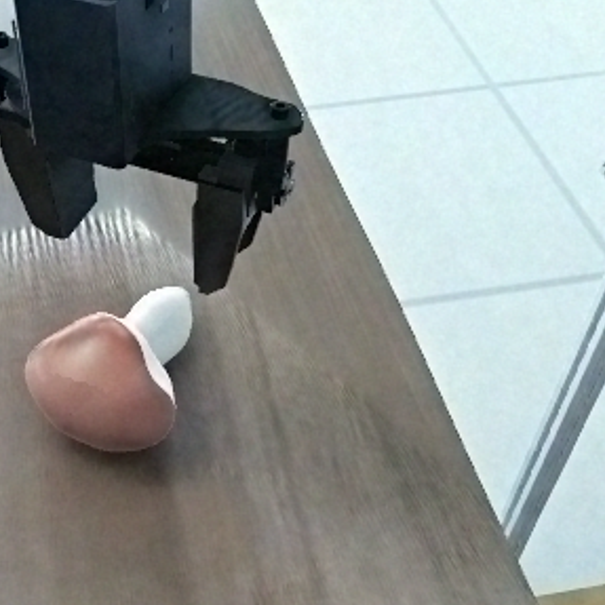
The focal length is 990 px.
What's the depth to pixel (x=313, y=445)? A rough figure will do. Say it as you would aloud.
thirty-six centimetres
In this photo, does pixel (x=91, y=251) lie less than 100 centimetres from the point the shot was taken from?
yes
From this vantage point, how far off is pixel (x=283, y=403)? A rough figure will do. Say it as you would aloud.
thirty-seven centimetres
